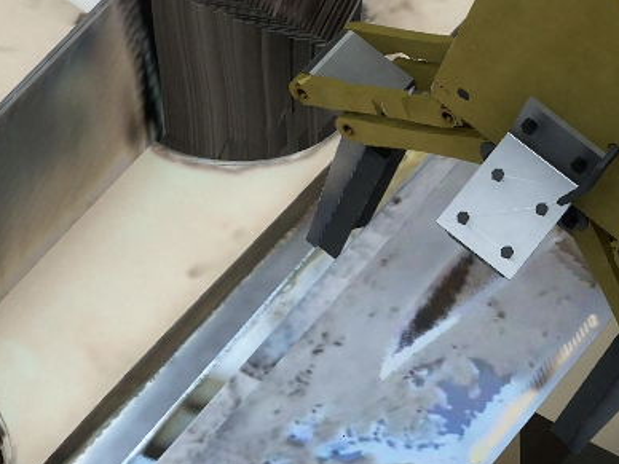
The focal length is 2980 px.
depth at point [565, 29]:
81cm.
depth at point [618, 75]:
81cm.
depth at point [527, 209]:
85cm.
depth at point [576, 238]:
88cm.
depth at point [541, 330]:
100cm.
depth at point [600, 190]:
85cm.
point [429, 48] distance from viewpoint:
91cm.
